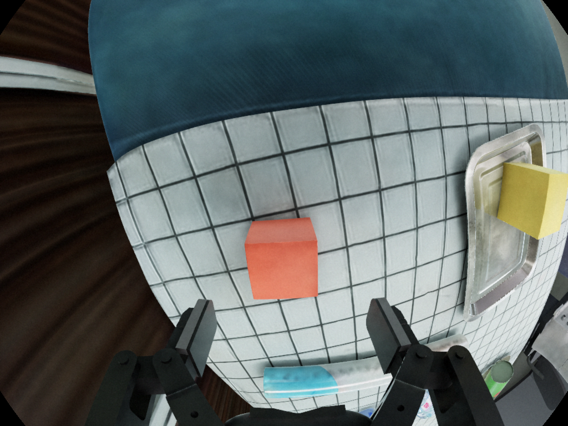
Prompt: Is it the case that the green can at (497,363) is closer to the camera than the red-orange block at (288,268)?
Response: no

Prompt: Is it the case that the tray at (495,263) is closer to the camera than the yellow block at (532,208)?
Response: no

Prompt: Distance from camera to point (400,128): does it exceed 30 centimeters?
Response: no

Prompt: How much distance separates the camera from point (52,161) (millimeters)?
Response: roughly 175 millimeters

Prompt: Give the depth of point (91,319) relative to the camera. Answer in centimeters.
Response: roughly 15.2 centimeters

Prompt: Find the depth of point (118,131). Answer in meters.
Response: roughly 0.173 meters

